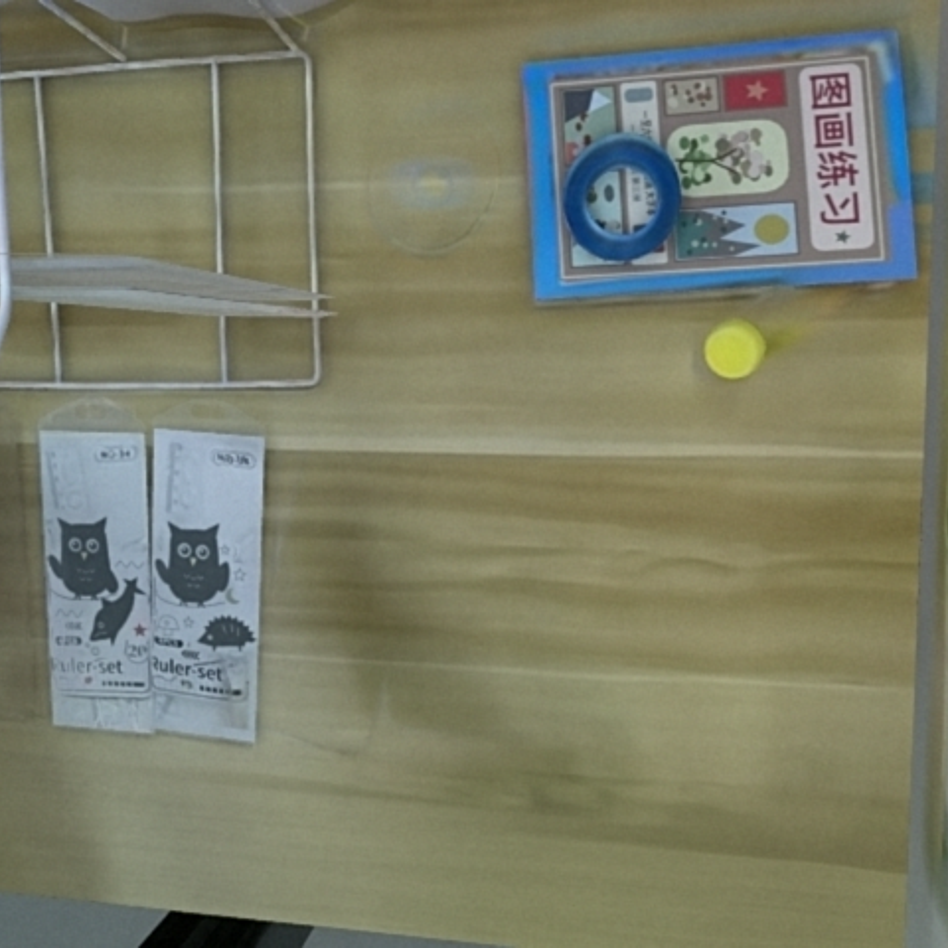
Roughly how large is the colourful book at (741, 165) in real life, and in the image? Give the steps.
Real size ≈ 21.3 cm
Edge pixels: (529, 182), (906, 153)
Size in the image = √((906 − 529)² + (182 − 153)²) = 378 px
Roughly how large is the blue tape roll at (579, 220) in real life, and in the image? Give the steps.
Real size ≈ 7.4 cm
Edge pixels: (622, 132), (622, 262)
Size in the image = 262 − 132 = 130 px
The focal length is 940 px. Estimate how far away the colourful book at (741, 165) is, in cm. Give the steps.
Distance from the camera = focal length × real size ÷ size in the image = 940 × 21.3 ÷ 378 = 53.0 cm
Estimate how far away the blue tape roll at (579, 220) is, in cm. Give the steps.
Distance from the camera = focal length × real size ÷ size in the image = 940 × 7.4 ÷ 130 = 53.5 cm
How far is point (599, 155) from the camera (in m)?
0.55
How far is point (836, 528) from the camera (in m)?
0.56
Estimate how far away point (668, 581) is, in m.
0.58
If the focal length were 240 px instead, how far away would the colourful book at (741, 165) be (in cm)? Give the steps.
Distance from the camera = focal length × real size ÷ size in the image = 240 × 21.3 ÷ 378 = 13.5 cm
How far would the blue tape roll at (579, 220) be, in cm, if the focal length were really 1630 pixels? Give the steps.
Distance from the camera = focal length × real size ÷ size in the image = 1630 × 7.4 ÷ 130 = 92.8 cm
